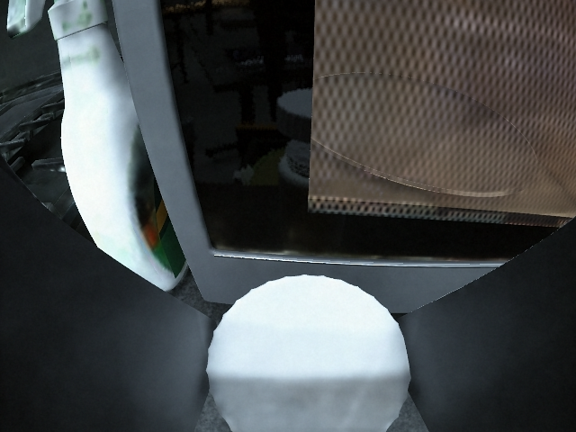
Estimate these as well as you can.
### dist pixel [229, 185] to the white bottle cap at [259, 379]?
approx. 86 millimetres

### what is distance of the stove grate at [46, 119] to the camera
approx. 293 millimetres

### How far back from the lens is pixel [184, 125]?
approx. 109 millimetres

